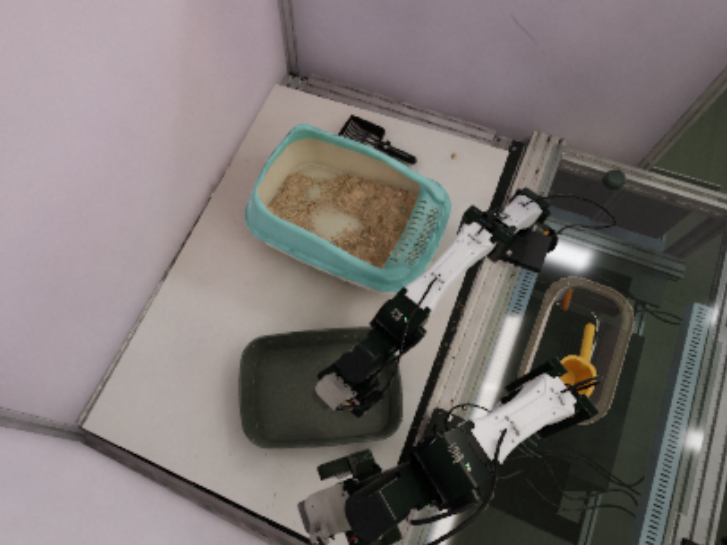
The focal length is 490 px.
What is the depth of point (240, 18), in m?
1.175
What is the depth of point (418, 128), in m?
1.384
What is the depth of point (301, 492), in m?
1.073
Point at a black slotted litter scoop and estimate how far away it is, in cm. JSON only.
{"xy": [360, 124], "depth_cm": 138.6}
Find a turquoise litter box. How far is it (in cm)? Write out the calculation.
Pixel: (289, 165)
Edges: (263, 168), (434, 253)
Apparent span = sqrt((434 - 263)**2 + (253 - 168)**2) = 191 px
Actual span ~ 48.5 cm
Distance = focal length * actual span / apparent span = 490 * 48.5 / 191 = 124.4 cm
